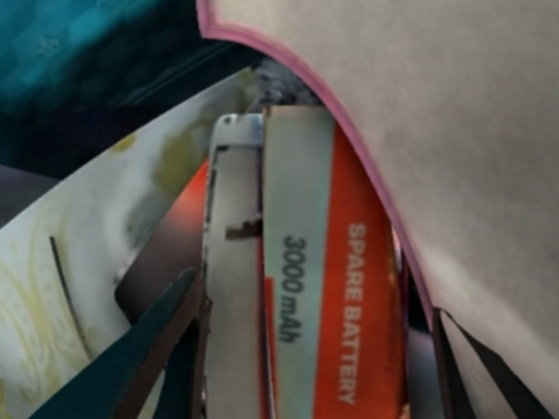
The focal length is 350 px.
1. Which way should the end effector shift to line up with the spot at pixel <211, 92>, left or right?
Left.
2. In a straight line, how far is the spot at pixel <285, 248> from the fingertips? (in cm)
Approximately 1.8 cm.
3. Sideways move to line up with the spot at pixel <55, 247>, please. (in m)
Left: 0.117 m.
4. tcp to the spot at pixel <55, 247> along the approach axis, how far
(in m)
Approximately 0.022 m.
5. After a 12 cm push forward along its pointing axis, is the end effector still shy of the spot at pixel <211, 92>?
No.
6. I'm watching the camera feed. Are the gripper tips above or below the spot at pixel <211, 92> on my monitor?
Below.
